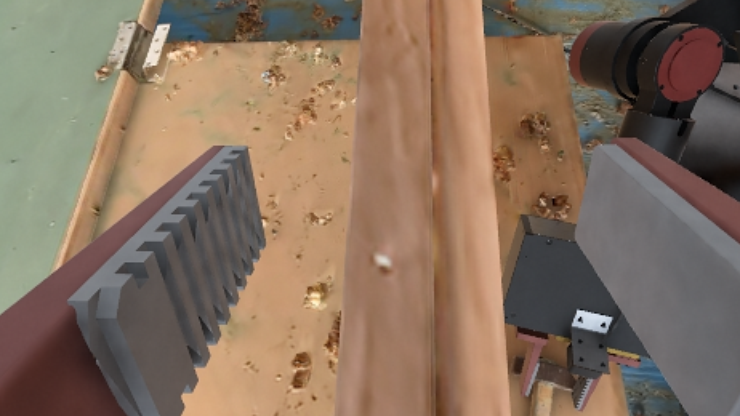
Question: Taking the wooden trim strip at column 375, row 295 as the reference, how far behind it is the spot at pixel column 77, row 61 in depth?
Answer: ~0.570 metres

Question: From where this photo was taken, how far away is the spot at pixel column 18, row 55?
Answer: ~0.648 metres

Question: Give me the depth of the spot at pixel column 409, row 197.
Answer: ~0.071 metres

Question: In this picture, how far from the camera is the spot at pixel column 47, row 197?
Answer: ~0.541 metres

Question: Compute the depth of the spot at pixel column 13, row 359 in camera coordinates.
Answer: ~0.033 metres

